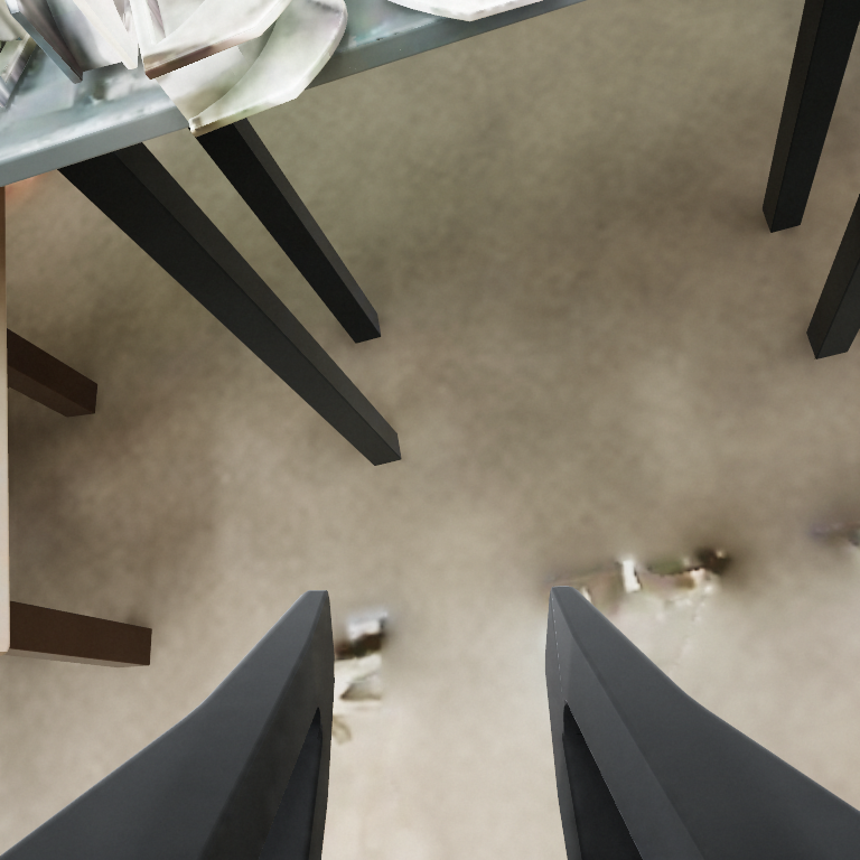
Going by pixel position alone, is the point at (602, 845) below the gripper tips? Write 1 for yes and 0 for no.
1.

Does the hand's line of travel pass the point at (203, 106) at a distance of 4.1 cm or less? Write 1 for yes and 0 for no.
0

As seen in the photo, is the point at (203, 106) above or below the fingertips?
The point at (203, 106) appears above the fingertips in the photo.

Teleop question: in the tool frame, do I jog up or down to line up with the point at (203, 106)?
The gripper should go up.

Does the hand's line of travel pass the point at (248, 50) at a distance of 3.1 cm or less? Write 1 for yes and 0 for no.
0

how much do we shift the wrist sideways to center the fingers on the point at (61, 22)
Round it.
Maybe 11 cm left.

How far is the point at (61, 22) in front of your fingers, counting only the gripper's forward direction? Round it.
22 cm.

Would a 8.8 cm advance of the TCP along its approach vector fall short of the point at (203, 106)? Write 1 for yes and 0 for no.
1

